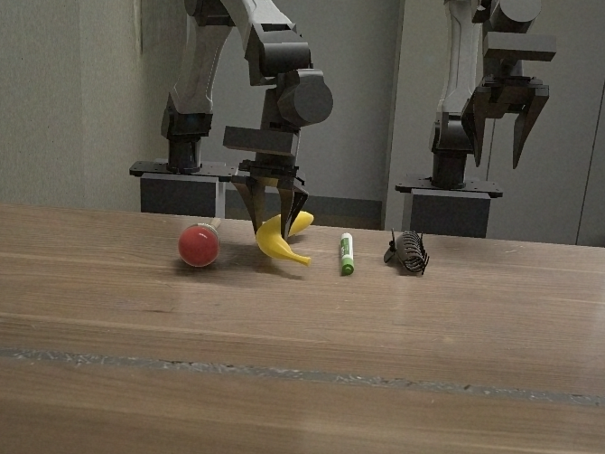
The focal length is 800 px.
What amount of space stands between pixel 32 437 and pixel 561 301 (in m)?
0.67

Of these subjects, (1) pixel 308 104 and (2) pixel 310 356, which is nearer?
(2) pixel 310 356

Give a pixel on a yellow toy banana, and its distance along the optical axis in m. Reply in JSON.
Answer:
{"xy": [267, 241], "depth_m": 1.085}

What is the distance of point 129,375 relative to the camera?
814 millimetres

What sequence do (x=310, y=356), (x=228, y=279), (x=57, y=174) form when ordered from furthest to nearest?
(x=57, y=174) → (x=228, y=279) → (x=310, y=356)

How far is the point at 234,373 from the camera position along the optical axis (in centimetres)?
82.8

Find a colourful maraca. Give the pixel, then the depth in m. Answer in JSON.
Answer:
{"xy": [199, 244], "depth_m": 1.051}

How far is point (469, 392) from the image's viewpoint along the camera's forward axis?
81.8 centimetres

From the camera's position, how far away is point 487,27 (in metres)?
1.17

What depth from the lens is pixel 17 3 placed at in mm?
1902

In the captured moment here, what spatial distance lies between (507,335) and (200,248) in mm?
402

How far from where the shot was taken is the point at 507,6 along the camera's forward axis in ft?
3.56

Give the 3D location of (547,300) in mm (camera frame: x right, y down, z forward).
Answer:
(317, 95, 1043)

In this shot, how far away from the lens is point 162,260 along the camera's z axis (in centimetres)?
110.1

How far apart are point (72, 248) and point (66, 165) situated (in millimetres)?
1265

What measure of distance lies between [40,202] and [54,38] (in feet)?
1.45

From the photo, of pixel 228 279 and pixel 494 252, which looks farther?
pixel 494 252

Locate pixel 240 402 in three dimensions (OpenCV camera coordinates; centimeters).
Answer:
(-6.0, 17.0, 77.8)

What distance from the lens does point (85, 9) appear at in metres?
2.37
